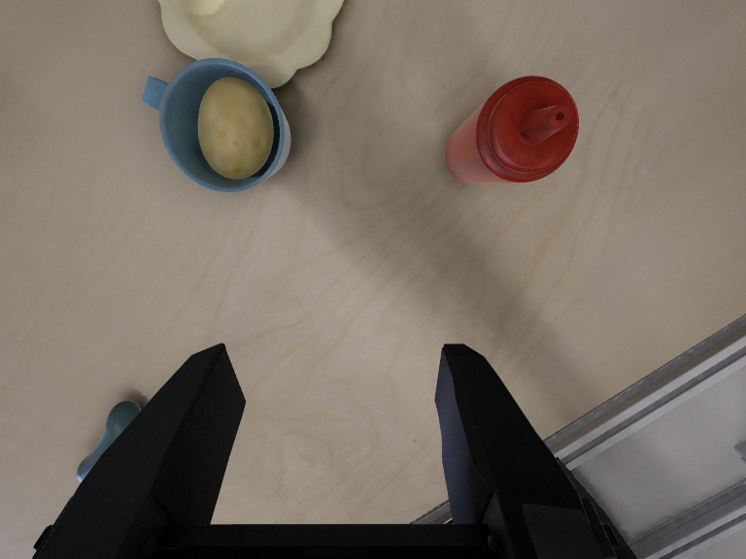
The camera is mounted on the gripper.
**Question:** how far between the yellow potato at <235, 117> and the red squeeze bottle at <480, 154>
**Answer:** I'd say 113 mm.

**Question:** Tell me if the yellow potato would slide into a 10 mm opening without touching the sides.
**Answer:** Nope.

